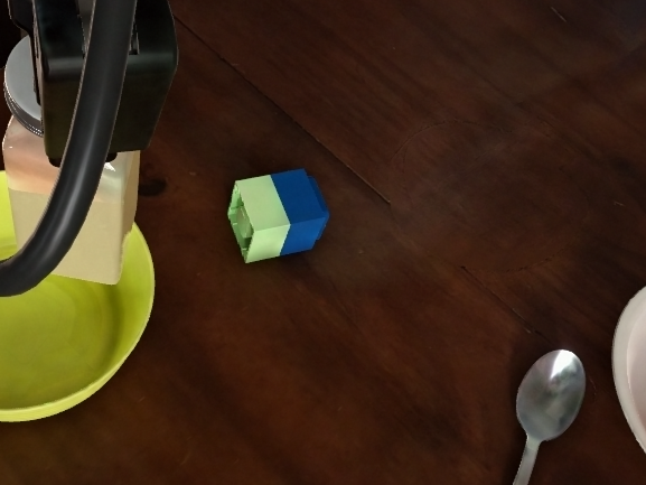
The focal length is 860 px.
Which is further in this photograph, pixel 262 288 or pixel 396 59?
pixel 396 59

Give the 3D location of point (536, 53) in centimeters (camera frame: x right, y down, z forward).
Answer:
(14.1, -12.7, 58.7)

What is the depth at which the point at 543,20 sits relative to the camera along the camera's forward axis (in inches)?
23.85

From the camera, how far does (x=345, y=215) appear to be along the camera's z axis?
483 mm

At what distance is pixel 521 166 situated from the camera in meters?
0.531

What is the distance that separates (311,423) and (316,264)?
0.088 meters

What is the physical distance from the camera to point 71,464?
1.240 ft

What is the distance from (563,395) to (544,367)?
16mm

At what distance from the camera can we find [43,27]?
0.526 feet

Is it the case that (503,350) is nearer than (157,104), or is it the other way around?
(157,104)

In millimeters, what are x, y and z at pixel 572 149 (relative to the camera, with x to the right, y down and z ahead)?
(153, -58, 548)

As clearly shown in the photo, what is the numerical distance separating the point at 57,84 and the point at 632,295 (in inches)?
16.04

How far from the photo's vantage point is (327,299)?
0.453m

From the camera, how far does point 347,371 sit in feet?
1.425

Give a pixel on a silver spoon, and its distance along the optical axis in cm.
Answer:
(562, 393), 44.7 cm

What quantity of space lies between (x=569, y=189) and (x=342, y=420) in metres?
0.211

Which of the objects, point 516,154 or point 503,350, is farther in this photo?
point 516,154

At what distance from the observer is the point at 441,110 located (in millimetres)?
541
